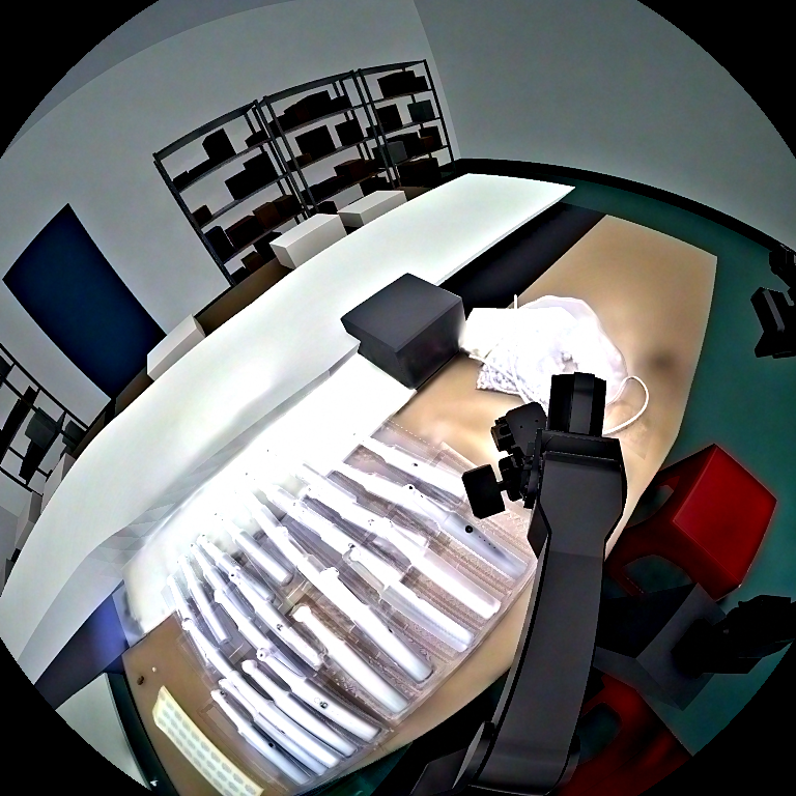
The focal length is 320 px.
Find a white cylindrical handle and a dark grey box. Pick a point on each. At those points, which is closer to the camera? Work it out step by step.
White cylindrical handle: pixel (382, 630), depth ≈ 31.9 cm
Dark grey box: pixel (427, 332), depth ≈ 54.1 cm
Compare the depths: 31.9 < 54.1
Answer: white cylindrical handle
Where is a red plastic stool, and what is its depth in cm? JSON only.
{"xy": [710, 488], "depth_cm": 50.7}
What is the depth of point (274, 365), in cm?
66.7
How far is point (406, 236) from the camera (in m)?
0.866
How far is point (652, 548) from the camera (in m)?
0.593
